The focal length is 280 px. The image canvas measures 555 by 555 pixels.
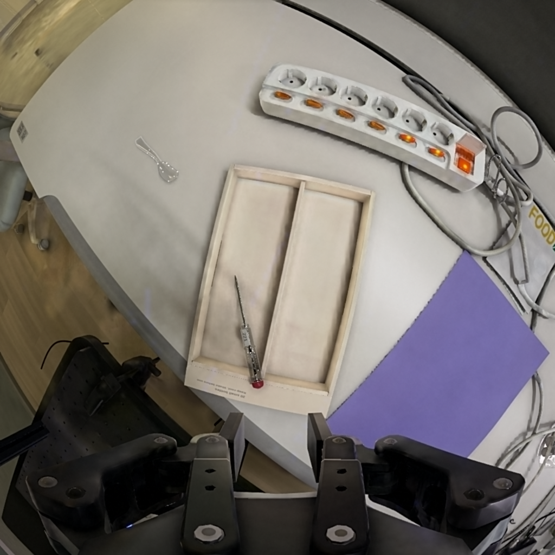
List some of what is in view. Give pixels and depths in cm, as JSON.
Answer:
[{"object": "screwdriver", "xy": [250, 349], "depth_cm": 32.0}, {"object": "white power strip", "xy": [355, 118], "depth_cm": 30.9}, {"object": "clear plastic spoon", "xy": [172, 173], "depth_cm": 36.2}]

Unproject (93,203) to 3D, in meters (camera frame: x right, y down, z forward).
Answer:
(-0.295, -0.119, 0.373)

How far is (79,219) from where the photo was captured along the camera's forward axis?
37.4cm

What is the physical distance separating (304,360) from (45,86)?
2.682 feet

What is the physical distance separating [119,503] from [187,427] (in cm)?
123.5

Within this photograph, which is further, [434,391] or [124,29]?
[124,29]

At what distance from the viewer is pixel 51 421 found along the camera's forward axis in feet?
1.10

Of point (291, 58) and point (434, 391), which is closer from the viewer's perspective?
point (434, 391)

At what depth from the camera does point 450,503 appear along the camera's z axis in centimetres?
4.6

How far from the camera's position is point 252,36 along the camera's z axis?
362 mm

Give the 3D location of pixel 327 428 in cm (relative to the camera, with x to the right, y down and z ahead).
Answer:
(2.2, 6.7, 11.1)

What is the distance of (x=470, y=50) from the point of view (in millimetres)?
314

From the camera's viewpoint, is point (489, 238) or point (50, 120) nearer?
point (489, 238)

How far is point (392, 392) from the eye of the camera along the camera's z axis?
0.34 meters

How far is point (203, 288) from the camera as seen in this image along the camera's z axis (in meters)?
0.33

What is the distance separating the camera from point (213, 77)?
14.33 inches

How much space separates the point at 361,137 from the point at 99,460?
0.39 m

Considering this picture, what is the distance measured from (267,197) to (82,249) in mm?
309
